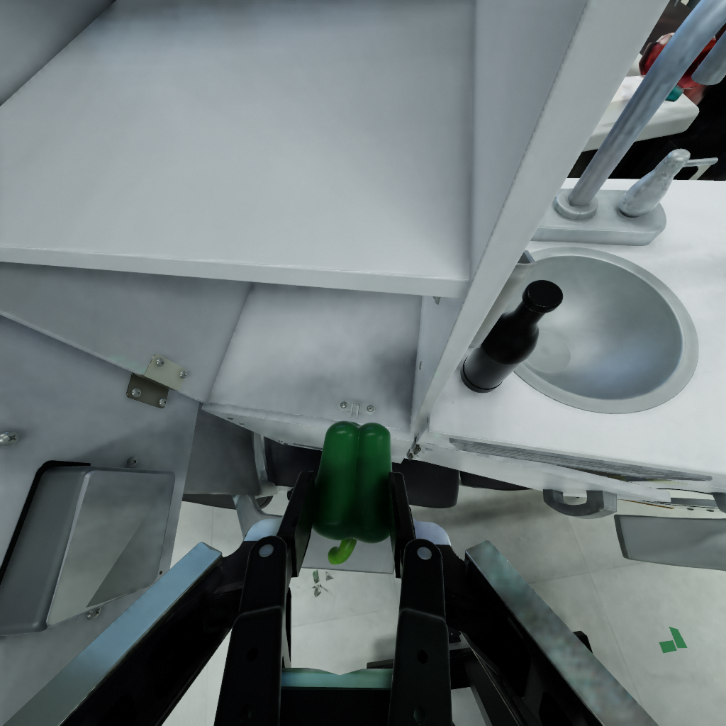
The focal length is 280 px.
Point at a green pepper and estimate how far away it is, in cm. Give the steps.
Location: (366, 462)
Endpoints: (350, 556), (354, 422)
Span in pixels = sqrt((354 - 350)^2 + (556 - 422)^2) = 134 px
Real span ≈ 6.7 cm
Distance from the camera = focal length * real span / span in pixels = 280 * 6.7 / 134 = 14.0 cm
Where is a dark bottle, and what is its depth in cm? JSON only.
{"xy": [521, 324], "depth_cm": 14.9}
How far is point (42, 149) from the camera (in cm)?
12.7
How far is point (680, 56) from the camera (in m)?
0.17
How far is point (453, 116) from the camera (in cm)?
11.5
